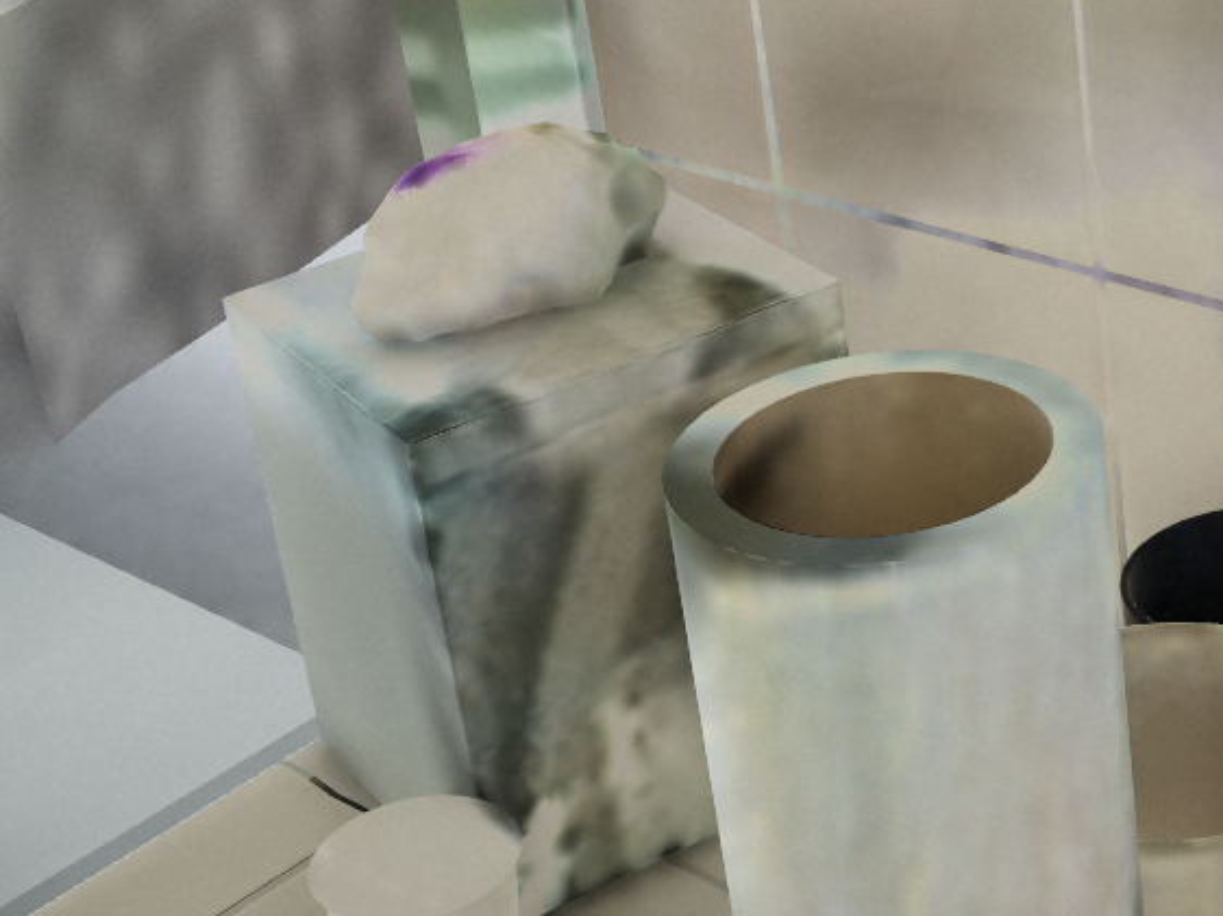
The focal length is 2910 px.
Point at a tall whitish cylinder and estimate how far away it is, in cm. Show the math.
Position in the image: (904, 638)
Endpoints: (692, 660), (1120, 624)
Span in pixels = √((1120 - 692)² + (660 - 624)²) = 430 px
True span ≈ 5.2 cm
Distance from the camera = focal length × true span / span in pixels = 2910 × 5.2 / 430 = 35.2 cm
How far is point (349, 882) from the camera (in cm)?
66.4
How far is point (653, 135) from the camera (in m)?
0.823
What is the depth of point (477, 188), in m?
0.693
